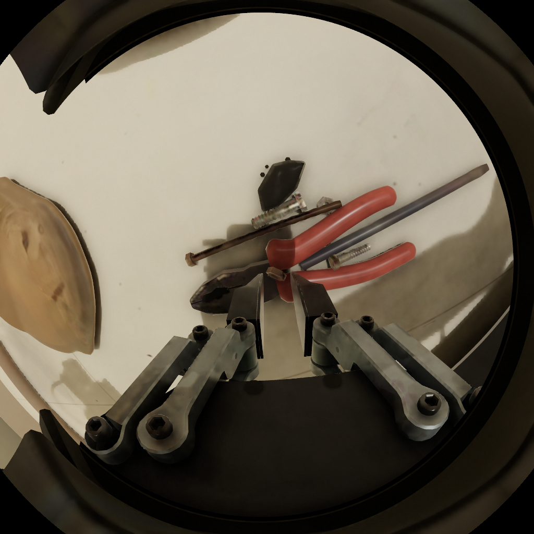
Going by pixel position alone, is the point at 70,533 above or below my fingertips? Below.
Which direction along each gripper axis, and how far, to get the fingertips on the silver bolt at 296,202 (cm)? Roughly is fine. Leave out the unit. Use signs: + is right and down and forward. (1, -4, 2)
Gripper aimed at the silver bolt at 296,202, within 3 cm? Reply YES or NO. NO.
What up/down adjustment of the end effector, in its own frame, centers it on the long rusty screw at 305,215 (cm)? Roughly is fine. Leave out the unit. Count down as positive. -4
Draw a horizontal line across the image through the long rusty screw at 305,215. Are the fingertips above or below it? Below.
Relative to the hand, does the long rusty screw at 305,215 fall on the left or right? right
